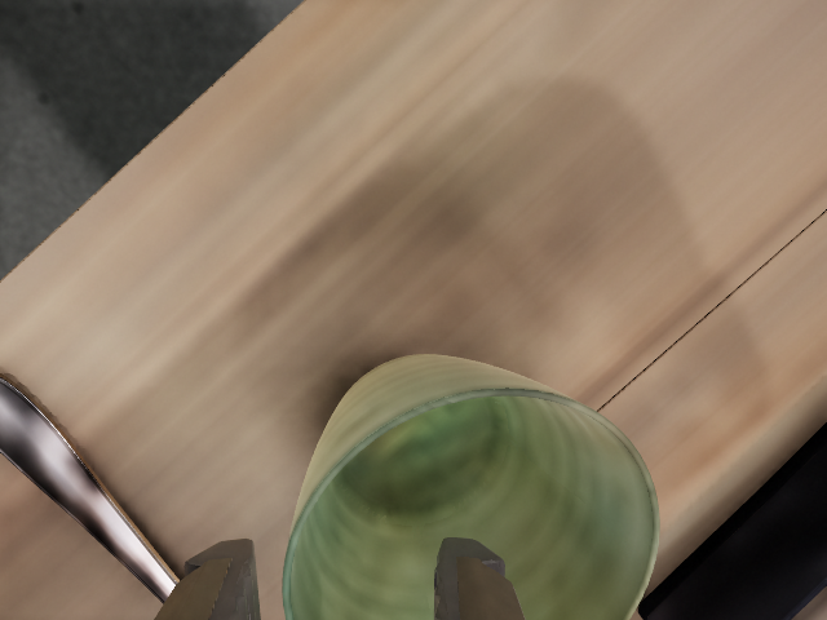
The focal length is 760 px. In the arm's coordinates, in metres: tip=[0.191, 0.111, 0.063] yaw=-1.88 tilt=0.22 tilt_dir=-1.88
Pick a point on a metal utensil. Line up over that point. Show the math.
Metal utensil: pixel (38, 441)
Spot straight below the gripper: (322, 464)
Gap right in the image ≈ -0.072 m
Gap up in the image ≈ 0.008 m
Image right, in the arm's axes = (cos(yaw), sin(yaw)) = (cos(-1.88), sin(-1.88)) = (-0.304, -0.953)
Image up, in the arm's axes = (-sin(yaw), cos(yaw)) = (0.953, -0.304)
Move = gap right × image right + gap up × image up = -0.072 × (-0.304, -0.953) + 0.008 × (0.953, -0.304) = (0.030, 0.066) m
New position = tip + move = (0.191, 0.111) + (0.030, 0.066) = (0.221, 0.177) m
Length of the move = √(0.030² + 0.066²) = 0.072 m
Lined up already (within 0.02 m)? 0.072 ≥ 0.02, so no
